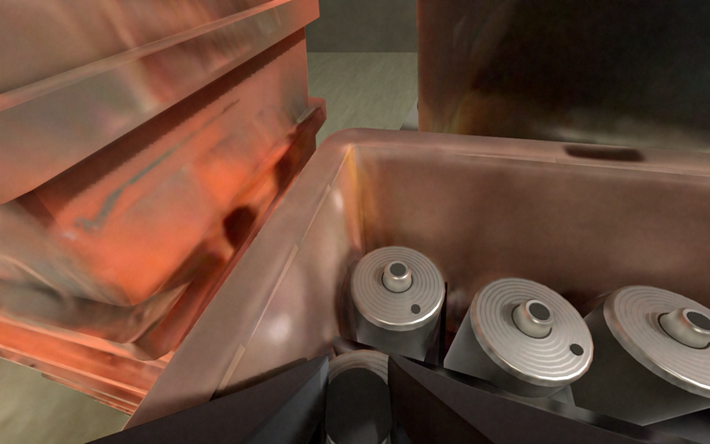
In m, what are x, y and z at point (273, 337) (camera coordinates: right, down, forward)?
(-0.017, 0.024, 0.057)

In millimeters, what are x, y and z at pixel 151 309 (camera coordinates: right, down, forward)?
(-104, 45, 141)

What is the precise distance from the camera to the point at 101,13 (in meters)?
0.105

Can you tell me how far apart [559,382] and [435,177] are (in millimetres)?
68

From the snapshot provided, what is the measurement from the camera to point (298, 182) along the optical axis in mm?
80

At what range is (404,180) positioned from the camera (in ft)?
0.328

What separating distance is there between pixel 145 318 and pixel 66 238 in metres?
0.052

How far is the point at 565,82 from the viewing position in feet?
0.309

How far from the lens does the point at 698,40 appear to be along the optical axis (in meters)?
0.075

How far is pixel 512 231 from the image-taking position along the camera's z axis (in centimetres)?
10.2

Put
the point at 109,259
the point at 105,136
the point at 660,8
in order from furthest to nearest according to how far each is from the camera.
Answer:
the point at 109,259 > the point at 105,136 > the point at 660,8

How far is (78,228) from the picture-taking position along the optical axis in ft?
0.351

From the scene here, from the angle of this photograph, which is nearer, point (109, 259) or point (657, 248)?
point (657, 248)

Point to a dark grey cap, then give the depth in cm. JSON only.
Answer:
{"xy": [364, 399], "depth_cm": 6.4}

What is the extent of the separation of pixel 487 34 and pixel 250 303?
0.120m

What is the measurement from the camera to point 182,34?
13.6 cm

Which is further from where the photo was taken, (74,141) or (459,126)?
(459,126)
